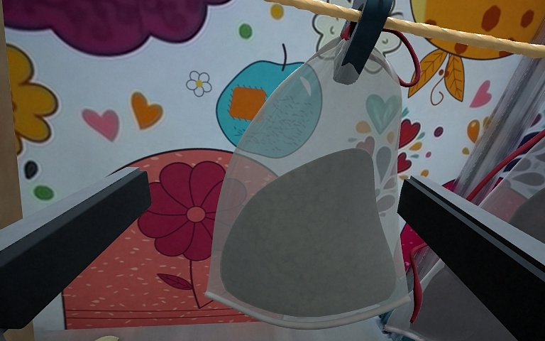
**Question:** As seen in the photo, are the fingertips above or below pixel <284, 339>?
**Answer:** The fingertips appear above pixel <284, 339> in the photo.

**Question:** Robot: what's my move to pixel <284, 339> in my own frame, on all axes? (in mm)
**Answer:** 18 millimetres right, 385 millimetres down and 229 millimetres forward from the fingertips.

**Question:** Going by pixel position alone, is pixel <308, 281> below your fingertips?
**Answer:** Yes.

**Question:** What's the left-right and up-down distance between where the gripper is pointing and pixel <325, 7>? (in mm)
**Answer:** Move 18 millimetres right and 59 millimetres up to align with pixel <325, 7>.

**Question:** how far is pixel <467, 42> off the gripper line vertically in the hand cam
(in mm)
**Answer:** Looks like 47 millimetres up.

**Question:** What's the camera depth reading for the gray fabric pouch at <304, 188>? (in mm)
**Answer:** I'd say 106 millimetres.

